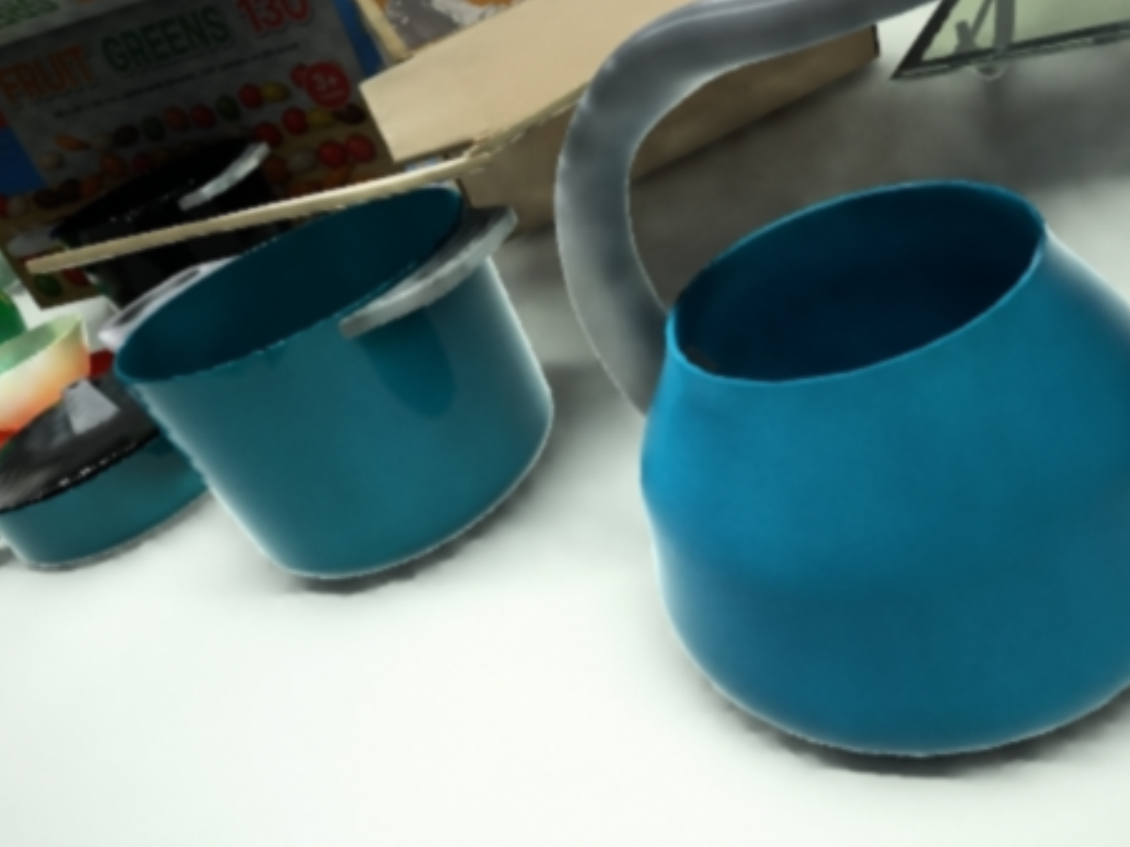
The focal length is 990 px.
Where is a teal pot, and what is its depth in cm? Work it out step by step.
Position in the image: (296, 407)
Opposite edges: (185, 458), (520, 328)
Span in pixels = √((520 − 185)² + (458 − 328)²) = 359 px
Actual span ≈ 10.2 cm
Depth = focal length × actual span ÷ span in pixels = 990 × 10.2 ÷ 359 = 28.1 cm
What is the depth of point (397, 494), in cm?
28.2
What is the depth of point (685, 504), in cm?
18.9
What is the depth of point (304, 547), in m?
0.290
